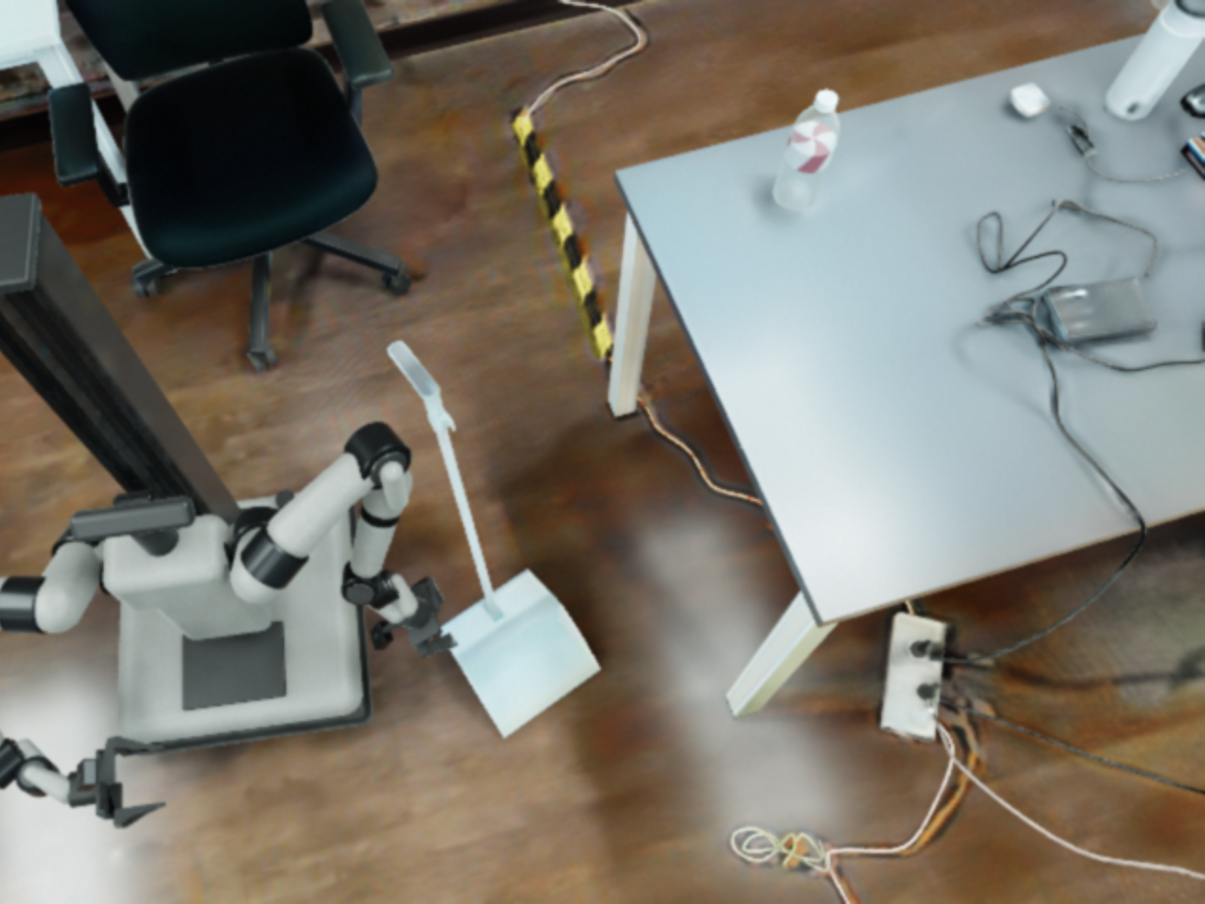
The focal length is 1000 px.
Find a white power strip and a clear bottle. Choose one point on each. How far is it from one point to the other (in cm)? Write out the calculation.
White power strip: at (912, 705), depth ≈ 200.2 cm
Clear bottle: at (804, 144), depth ≈ 150.2 cm
Difference in the image plane ≈ 103.7 cm
Depth difference = 200.2 − 150.2 = 50.0 cm
Straight-line distance = √(difference in the image plane² + depth difference²) = √(103.7² + 50.0²) = 115.1 cm
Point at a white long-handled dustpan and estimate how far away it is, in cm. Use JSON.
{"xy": [531, 637], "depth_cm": 213.0}
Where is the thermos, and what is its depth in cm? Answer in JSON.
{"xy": [1160, 64], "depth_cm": 158.0}
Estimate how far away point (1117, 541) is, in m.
2.169
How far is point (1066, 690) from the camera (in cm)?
203.5
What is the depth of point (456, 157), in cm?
274.0
